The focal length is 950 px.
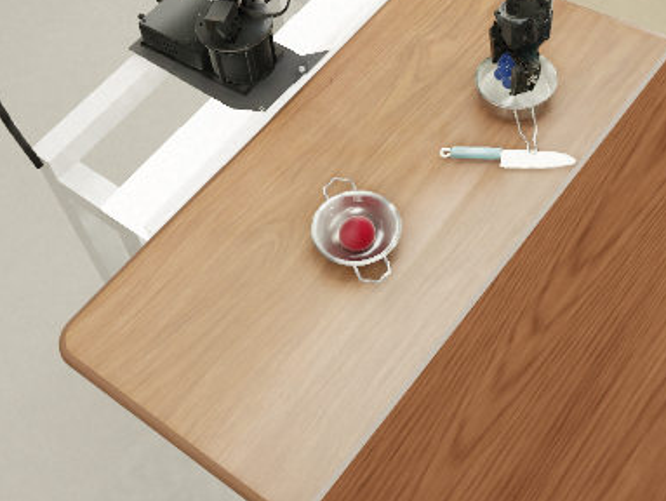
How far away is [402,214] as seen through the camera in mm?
1105

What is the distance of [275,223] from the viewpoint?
43.88 inches

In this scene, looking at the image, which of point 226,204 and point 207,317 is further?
point 226,204

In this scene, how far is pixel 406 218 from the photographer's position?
110.2 cm

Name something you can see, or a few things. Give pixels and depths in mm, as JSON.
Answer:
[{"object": "knife", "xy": [517, 159], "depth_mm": 1125}, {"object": "silver container", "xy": [383, 211], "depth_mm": 1089}]

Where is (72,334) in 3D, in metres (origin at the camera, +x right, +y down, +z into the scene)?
(-0.292, 0.096, 1.059)

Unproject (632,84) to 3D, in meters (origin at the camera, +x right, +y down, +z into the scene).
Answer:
(0.358, -0.200, 1.175)

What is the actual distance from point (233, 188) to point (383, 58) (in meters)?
0.272

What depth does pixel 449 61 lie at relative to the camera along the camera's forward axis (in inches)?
48.20

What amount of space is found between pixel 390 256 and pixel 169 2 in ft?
1.644

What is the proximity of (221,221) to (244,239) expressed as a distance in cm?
3.9

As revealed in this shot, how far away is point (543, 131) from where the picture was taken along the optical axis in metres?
1.150

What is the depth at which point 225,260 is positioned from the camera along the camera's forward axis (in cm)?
109.4

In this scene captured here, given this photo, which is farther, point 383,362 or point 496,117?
point 496,117

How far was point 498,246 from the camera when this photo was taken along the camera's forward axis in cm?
107.1

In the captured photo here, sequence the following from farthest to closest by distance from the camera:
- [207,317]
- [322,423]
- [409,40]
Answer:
[409,40]
[207,317]
[322,423]

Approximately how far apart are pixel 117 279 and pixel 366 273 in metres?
0.287

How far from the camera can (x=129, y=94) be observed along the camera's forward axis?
4.248ft
